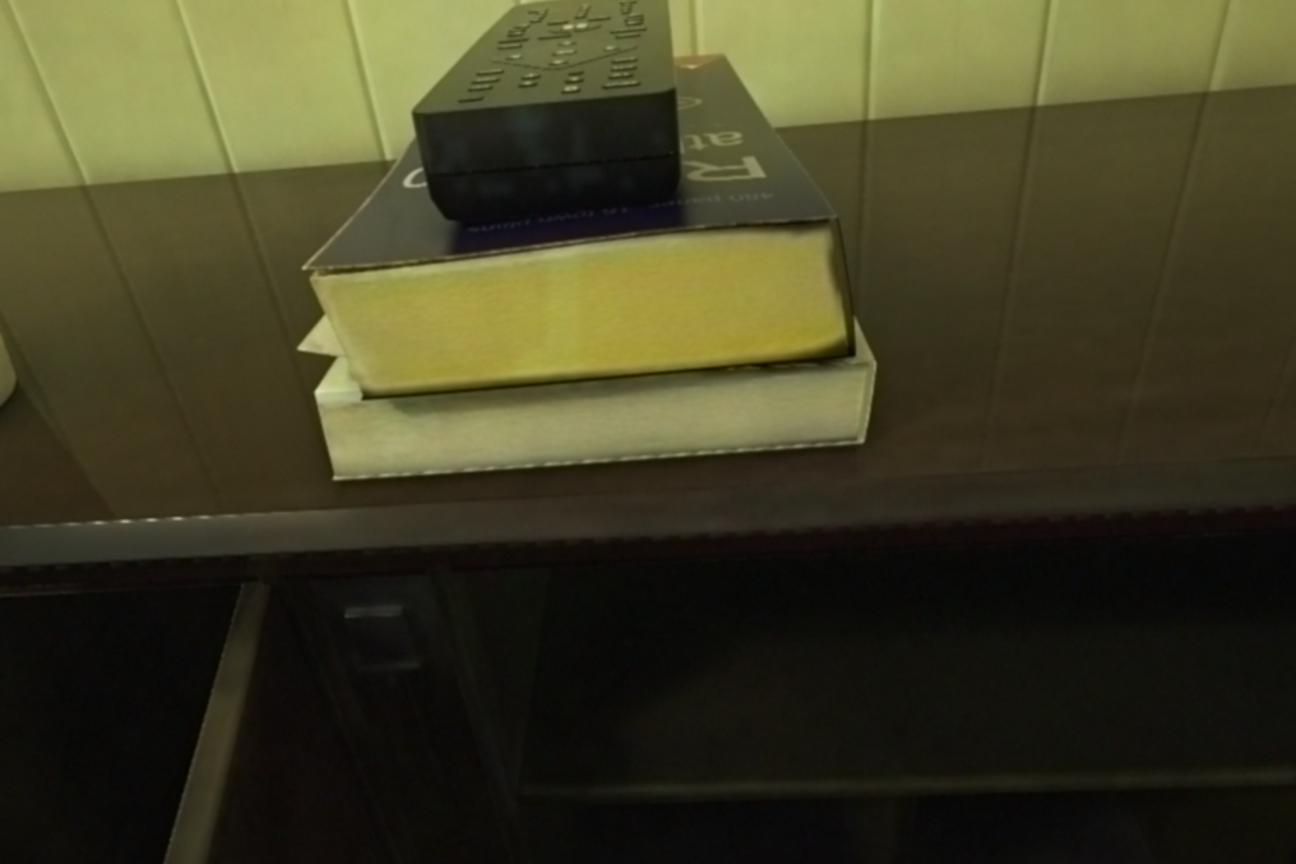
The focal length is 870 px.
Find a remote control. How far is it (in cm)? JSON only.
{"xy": [521, 129], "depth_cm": 17.7}
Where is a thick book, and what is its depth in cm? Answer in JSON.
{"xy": [690, 258], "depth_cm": 17.6}
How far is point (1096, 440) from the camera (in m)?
0.20
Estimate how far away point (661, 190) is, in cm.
18.3
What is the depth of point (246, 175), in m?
0.43
